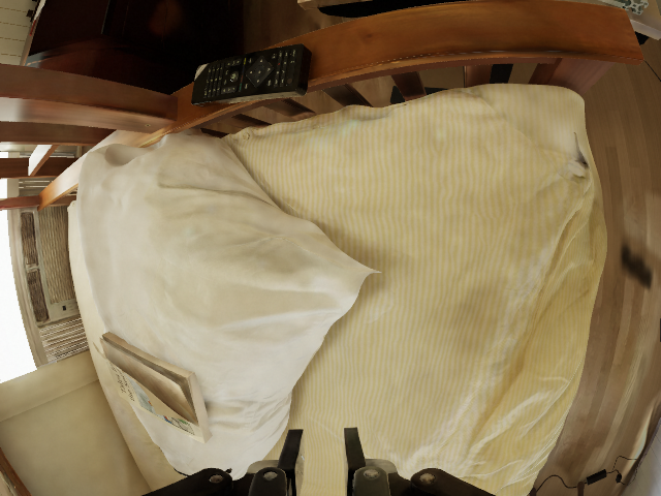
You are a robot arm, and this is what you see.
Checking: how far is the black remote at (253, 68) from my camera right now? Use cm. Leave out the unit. 28
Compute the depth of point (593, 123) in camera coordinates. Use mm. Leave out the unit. 781
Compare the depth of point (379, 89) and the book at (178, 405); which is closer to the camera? book at (178, 405)
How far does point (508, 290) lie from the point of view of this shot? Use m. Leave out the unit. 0.28
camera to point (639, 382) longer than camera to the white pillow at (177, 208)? yes
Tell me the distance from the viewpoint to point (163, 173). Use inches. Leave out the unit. 13
